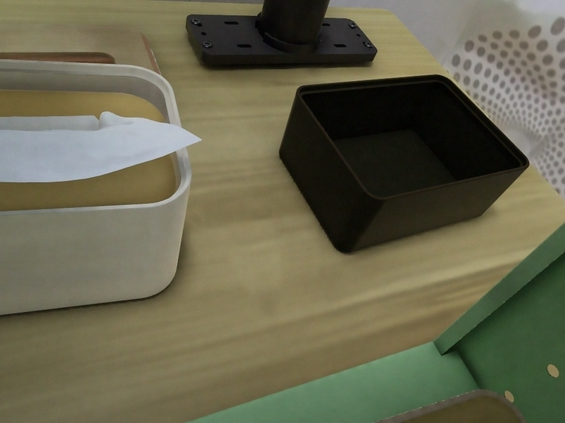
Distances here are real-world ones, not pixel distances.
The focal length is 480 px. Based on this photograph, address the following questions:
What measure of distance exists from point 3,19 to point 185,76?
0.169 meters

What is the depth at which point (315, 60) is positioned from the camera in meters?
0.496

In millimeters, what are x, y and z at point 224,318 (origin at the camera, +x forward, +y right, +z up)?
(297, -36, -66)

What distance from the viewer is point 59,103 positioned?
0.879ft

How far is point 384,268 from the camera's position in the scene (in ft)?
1.164

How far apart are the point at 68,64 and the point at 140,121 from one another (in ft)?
0.218

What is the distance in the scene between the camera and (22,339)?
258 millimetres

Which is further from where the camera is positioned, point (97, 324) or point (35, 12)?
point (35, 12)

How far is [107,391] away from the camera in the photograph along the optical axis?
253 mm

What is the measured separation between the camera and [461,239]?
1.297 feet

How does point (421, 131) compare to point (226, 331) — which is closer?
point (226, 331)

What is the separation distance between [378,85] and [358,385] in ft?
0.859

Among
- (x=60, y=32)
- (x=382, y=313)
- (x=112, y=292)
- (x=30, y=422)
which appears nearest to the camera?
(x=30, y=422)

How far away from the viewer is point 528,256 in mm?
190

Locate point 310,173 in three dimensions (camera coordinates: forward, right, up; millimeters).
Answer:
(361, 21, 29)

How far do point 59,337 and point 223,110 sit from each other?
9.32 inches

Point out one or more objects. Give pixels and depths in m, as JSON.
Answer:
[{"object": "wooden box lid", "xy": [125, 39], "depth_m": 0.432}, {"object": "black tissue box", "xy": [346, 171], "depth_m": 0.318}]

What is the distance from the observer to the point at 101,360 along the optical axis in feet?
0.859
